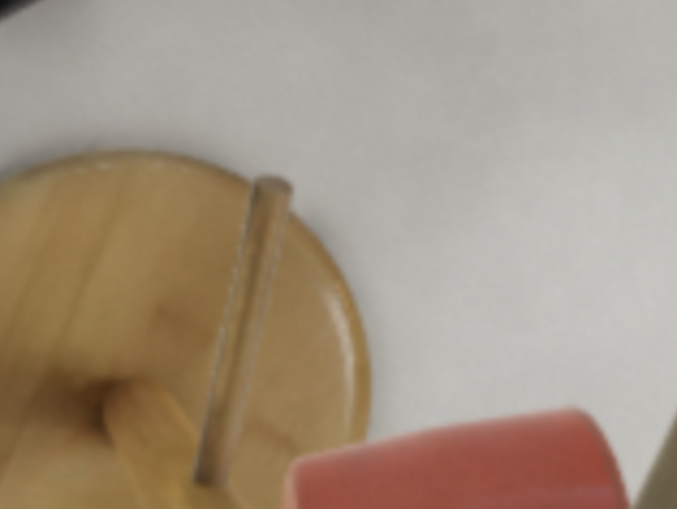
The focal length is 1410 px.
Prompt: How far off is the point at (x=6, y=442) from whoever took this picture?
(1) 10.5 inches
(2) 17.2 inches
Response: 2

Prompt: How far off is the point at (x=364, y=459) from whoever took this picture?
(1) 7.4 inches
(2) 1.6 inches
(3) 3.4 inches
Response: 1

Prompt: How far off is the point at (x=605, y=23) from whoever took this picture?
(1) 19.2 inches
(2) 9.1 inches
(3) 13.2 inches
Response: 1

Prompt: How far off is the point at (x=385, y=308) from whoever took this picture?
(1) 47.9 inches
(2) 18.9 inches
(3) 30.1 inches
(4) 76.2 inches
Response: 2

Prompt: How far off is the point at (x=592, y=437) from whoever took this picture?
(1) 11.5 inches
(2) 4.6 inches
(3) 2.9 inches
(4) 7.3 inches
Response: 4

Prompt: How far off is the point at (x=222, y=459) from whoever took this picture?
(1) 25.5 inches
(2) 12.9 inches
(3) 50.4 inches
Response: 2

